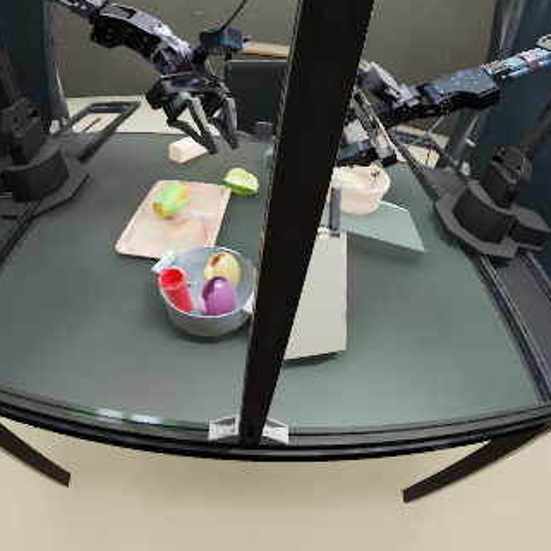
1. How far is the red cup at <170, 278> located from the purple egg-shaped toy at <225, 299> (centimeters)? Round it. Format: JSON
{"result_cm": 7}
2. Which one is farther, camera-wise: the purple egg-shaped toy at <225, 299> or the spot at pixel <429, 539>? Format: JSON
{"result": "spot at pixel <429, 539>"}
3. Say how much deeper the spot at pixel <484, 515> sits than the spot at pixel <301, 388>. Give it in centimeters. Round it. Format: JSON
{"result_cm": 47}
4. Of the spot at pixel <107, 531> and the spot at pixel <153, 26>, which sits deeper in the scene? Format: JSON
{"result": "spot at pixel <107, 531>"}
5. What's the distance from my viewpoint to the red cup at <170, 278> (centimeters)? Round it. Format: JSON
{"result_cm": 37}
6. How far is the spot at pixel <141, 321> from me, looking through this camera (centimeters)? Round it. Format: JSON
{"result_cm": 40}
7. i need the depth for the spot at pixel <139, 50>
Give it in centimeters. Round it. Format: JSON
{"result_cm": 41}
